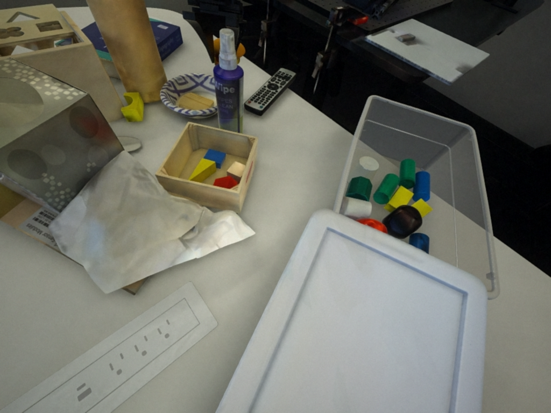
What is the depth value of the white rectangular slab @ 457,58? Tell me briefly. -> Estimated at 488 mm.
Let me check the distance from the spray bottle @ 231,109 to the crumpled sheet @ 149,234. Tell me briefly. -> Estimated: 265 mm.
depth from camera for the point at 61,168
Answer in a sentence. -> It's roughly 264 mm from the lens.
what is distance between the white rectangular slab @ 457,58 and the point at 194,179
Tell me briefly. -> Somewhere around 591 mm.
From where this photo was taken, how far away is the spray bottle @ 231,109? Tell me briefly. -> Depth: 431 mm.
